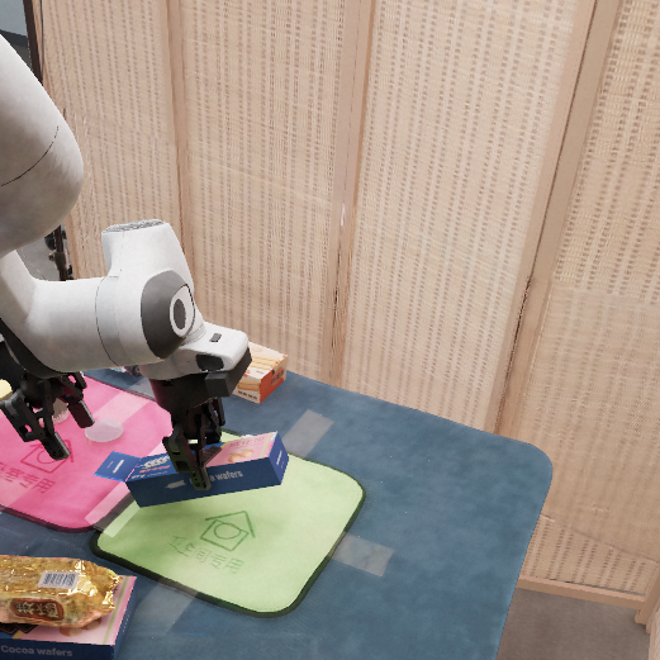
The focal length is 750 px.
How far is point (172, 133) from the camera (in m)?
1.810
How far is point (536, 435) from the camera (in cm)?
165.2
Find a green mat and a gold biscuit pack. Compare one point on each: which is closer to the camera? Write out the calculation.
Green mat: at (238, 537), depth ≈ 101.6 cm
Gold biscuit pack: at (77, 602), depth ≈ 80.6 cm
Compare the depths: 80.6 < 101.6
Closer to the camera: gold biscuit pack
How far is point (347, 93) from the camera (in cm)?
153.4
